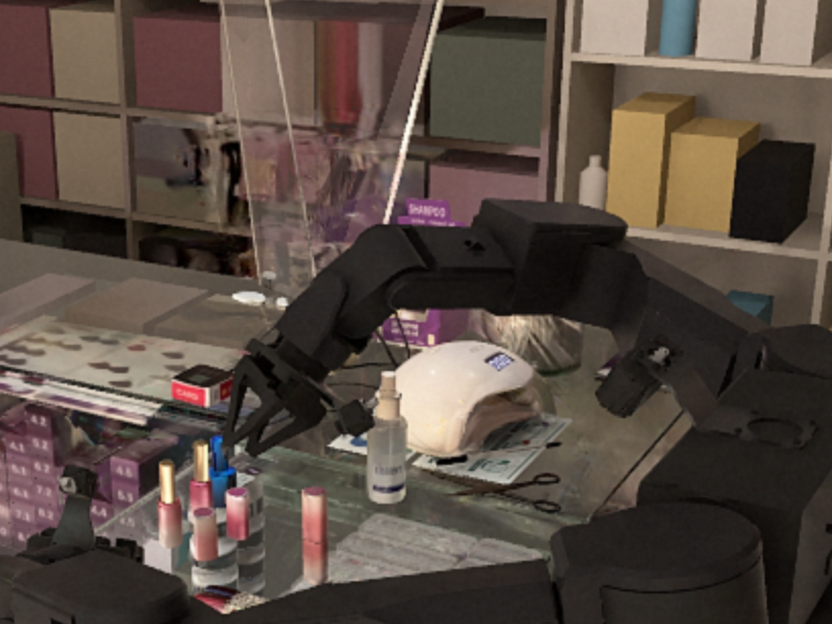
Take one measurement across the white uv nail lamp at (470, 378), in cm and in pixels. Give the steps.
True size ~ 12.5 cm
Endpoints: (461, 340), (485, 440)
Size in pixels = sqrt((485 - 461)**2 + (440 - 340)**2) = 103 px
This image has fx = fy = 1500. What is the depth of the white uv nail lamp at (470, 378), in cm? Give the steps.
Depth = focal length * true size / size in pixels = 1500 * 12.5 / 103 = 182.0 cm
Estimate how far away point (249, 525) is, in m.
1.61
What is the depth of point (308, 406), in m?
1.48
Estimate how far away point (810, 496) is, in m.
1.03
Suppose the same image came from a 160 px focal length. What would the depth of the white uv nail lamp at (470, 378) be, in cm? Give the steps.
Depth = focal length * true size / size in pixels = 160 * 12.5 / 103 = 19.4 cm
